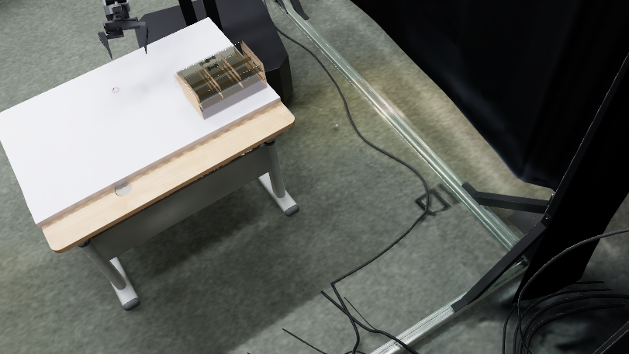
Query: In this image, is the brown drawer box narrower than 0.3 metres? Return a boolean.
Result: True
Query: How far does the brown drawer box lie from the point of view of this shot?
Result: Approx. 1.64 metres.
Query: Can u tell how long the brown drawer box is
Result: Approx. 0.26 metres.
